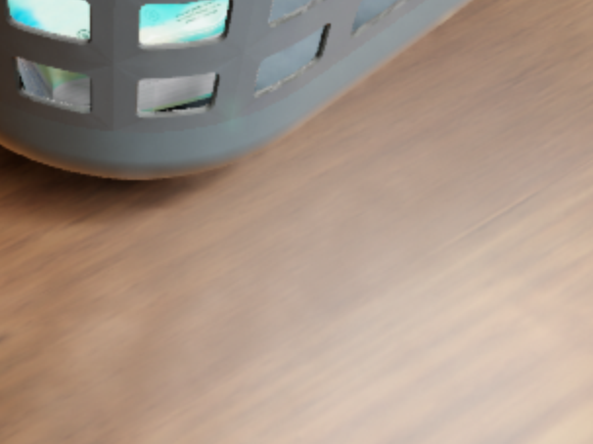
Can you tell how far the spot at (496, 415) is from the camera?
The depth is 30.1 centimetres.
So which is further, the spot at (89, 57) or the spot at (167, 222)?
Probably the spot at (167, 222).
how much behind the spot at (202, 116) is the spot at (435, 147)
Roughly 6.7 centimetres farther from the camera.
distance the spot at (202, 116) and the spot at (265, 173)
~5.7 centimetres
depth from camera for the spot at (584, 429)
Roughly 30.2 centimetres.
